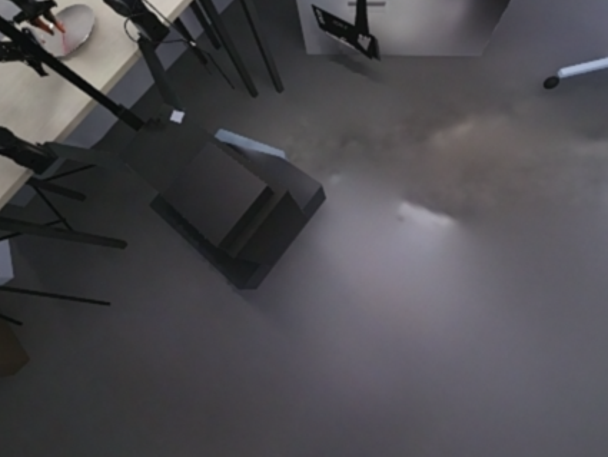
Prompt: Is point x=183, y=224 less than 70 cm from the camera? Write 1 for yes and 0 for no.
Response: 0

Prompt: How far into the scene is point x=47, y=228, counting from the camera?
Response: 120.6 cm

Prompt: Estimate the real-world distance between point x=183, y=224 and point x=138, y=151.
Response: 43.9 cm

